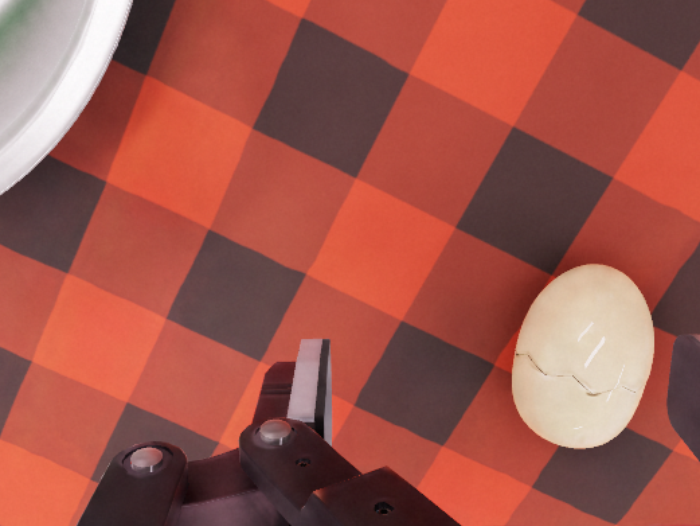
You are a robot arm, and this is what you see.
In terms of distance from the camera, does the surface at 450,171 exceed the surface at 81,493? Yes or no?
No
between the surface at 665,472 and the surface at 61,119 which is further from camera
The surface at 665,472
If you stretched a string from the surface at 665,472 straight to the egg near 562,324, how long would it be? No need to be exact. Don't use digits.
Ten centimetres
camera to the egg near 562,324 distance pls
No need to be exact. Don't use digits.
Twenty-four centimetres
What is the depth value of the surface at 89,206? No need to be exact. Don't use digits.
Twenty-six centimetres
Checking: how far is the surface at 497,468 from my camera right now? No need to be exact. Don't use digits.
Twenty-nine centimetres
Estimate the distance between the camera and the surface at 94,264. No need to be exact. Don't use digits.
Twenty-seven centimetres
